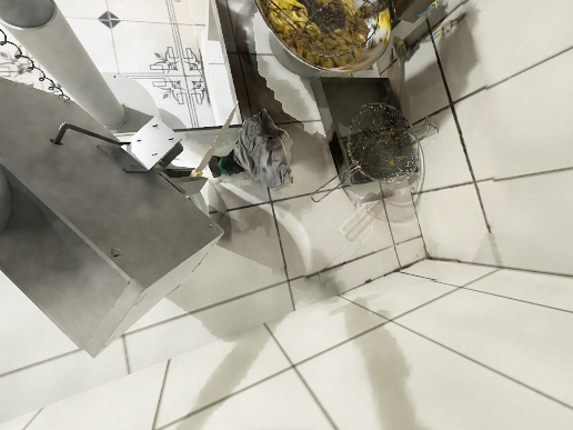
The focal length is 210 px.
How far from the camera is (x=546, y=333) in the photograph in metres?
0.554

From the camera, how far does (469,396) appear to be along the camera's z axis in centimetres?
43.4

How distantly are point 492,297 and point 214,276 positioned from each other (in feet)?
2.787

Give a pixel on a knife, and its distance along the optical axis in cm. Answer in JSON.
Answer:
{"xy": [229, 120], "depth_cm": 21.2}

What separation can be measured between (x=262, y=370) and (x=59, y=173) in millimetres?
621

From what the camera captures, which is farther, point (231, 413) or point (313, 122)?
point (313, 122)

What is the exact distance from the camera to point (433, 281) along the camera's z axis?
0.890 m

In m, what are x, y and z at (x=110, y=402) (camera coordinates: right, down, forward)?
(-0.449, 0.464, 0.516)

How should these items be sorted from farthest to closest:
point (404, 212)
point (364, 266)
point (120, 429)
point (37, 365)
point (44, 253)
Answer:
1. point (404, 212)
2. point (364, 266)
3. point (37, 365)
4. point (120, 429)
5. point (44, 253)

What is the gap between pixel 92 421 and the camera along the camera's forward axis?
1.537 feet

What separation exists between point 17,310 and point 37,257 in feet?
2.643

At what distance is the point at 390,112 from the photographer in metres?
1.071

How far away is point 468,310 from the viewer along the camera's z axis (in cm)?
67.9

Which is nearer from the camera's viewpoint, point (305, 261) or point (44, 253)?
point (44, 253)

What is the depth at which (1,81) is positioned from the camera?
98 millimetres

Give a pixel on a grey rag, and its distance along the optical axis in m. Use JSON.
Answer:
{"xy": [260, 146], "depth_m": 0.754}

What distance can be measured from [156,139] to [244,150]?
2.080 feet

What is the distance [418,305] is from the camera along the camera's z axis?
2.449 ft

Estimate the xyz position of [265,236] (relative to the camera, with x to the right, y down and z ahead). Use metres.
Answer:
(-0.091, 0.070, 0.804)
